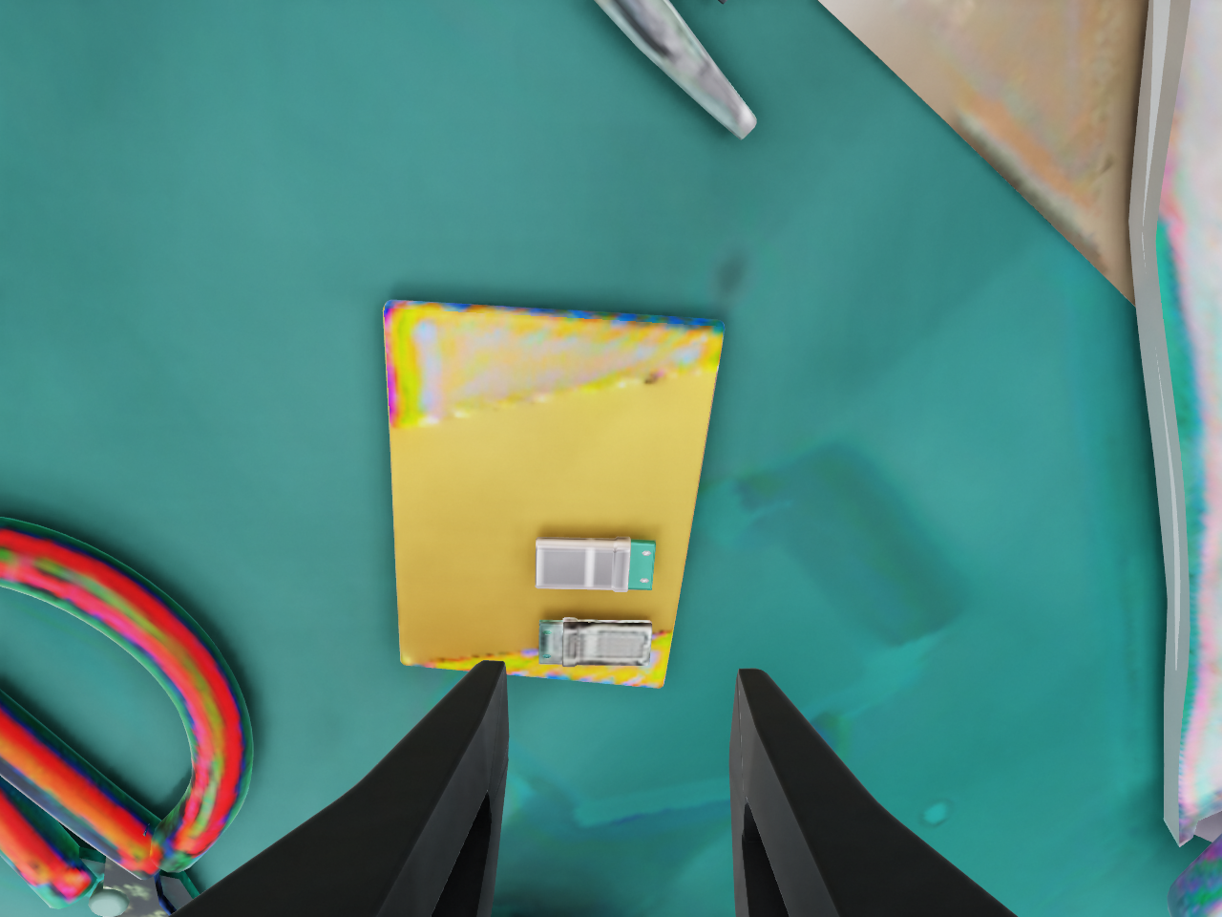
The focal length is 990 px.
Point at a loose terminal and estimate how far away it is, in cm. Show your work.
Position in the image: (573, 640)
Edges: (538, 641), (650, 641)
Apparent span = 650 - 538 = 112 px
Real span ≈ 1.7 cm
Distance = focal length · real span / apparent span = 990 · 1.7 / 112 = 15.0 cm
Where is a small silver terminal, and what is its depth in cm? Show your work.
Position in the image: (609, 568)
Edges: (535, 564), (653, 564)
Apparent span = 653 - 535 = 118 px
Real span ≈ 1.6 cm
Distance = focal length · real span / apparent span = 990 · 1.6 / 118 = 13.4 cm
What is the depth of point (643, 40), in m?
0.101
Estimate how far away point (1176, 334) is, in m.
0.114
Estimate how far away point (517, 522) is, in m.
0.137
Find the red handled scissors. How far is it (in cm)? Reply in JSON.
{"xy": [205, 683], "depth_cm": 14.6}
